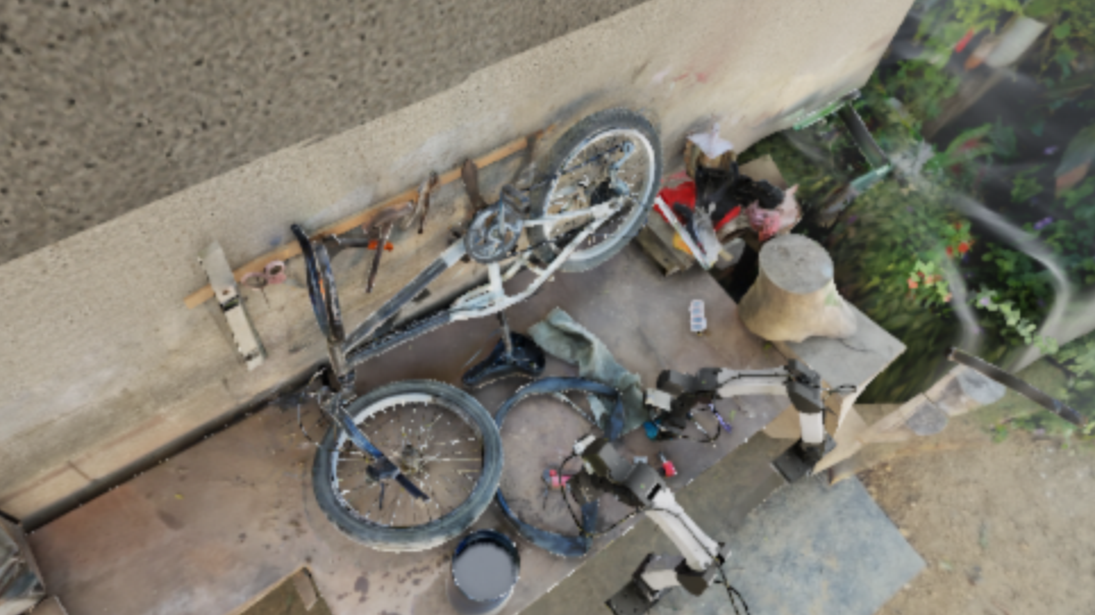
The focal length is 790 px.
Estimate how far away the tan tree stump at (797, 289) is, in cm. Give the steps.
Physical size ~ 33.4 cm
Edge pixels: (797, 234), (797, 342)
Apparent size = 342 - 234 = 108 px
Depth = focal length * physical size / apparent size = 790 * 33.4 / 108 = 244.3 cm
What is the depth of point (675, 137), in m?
2.655
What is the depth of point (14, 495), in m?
1.844
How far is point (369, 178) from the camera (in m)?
1.795
